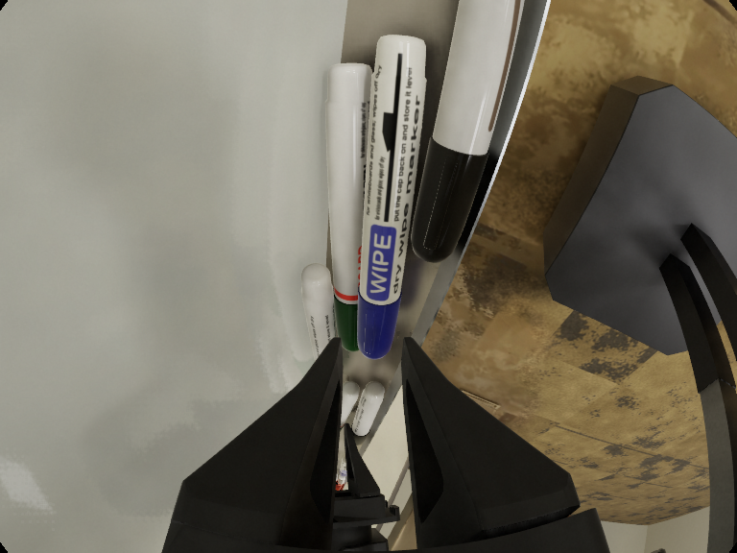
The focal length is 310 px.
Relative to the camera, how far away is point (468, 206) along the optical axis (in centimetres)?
9.6

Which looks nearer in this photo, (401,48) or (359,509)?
(401,48)

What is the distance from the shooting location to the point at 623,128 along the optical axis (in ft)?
1.366

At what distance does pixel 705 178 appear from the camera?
0.352 m

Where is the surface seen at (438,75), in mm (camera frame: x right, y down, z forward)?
(22, -64, 84)

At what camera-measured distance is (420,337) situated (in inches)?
6.05

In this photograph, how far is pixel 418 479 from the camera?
81mm

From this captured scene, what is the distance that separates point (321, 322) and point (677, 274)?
0.758 m

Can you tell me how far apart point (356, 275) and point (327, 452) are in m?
0.074

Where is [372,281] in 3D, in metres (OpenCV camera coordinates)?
(0.002, 0.002, 0.121)

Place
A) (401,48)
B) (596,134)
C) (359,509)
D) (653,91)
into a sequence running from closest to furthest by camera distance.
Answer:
(401,48) → (359,509) → (653,91) → (596,134)

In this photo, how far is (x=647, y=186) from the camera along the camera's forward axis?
446mm

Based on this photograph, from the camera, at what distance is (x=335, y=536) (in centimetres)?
20.9

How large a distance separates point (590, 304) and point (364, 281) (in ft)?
2.657

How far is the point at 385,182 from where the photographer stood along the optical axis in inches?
3.74

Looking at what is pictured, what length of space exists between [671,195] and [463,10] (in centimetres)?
72.0

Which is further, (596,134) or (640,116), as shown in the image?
(596,134)
